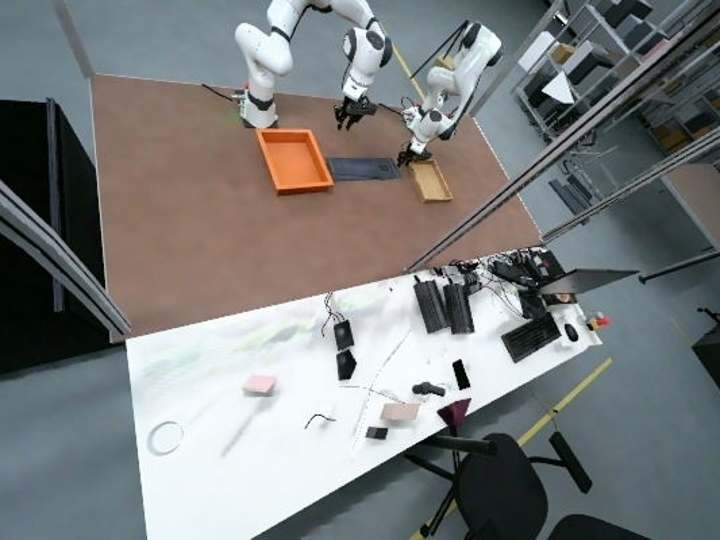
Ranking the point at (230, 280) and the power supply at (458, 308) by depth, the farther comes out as the power supply at (458, 308).
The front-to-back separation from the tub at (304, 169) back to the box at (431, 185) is 0.31 m.
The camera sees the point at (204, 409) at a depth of 0.98 m.
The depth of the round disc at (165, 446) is 0.90 m.
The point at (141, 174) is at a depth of 1.22 m.
